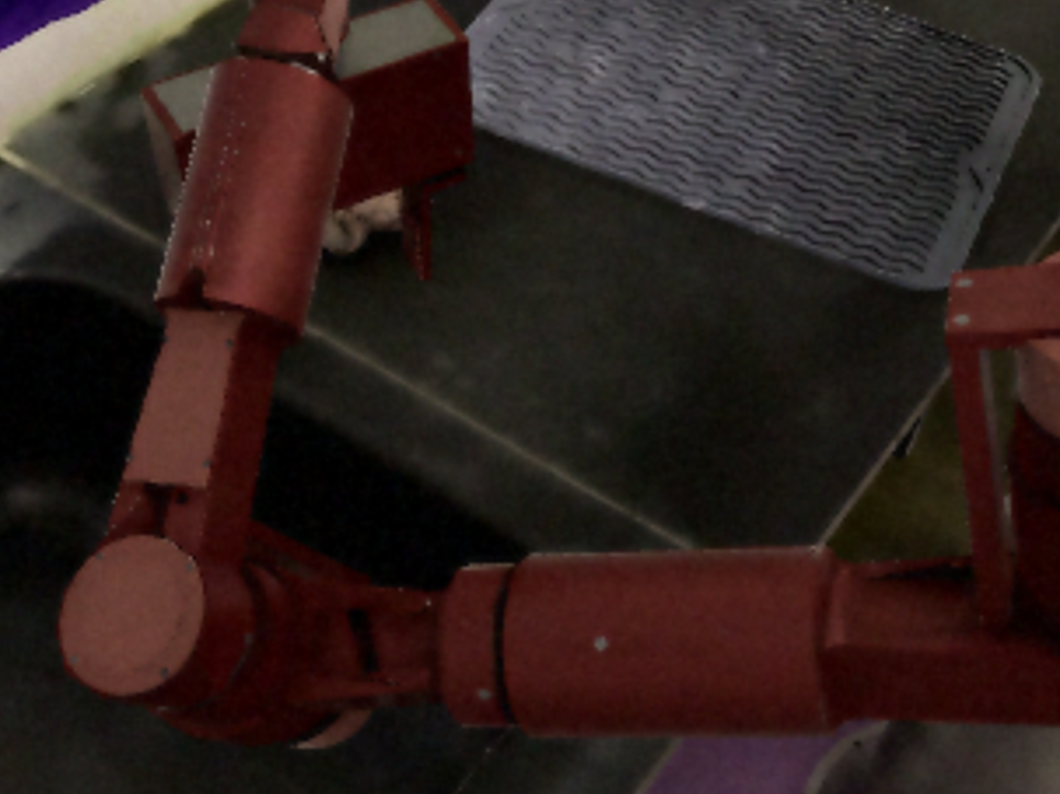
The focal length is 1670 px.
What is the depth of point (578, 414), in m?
1.010
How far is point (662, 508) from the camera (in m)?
0.972
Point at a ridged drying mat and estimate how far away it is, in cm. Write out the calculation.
Location: (757, 145)
Edges: (489, 0), (996, 184)
Size in the image = √((996 − 489)² + (184 − 0)²) = 539 px
Physical size ≈ 40.4 cm
Distance from the camera = focal length × physical size ÷ size in the image = 1670 × 40.4 ÷ 539 = 125.2 cm
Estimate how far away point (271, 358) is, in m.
0.678
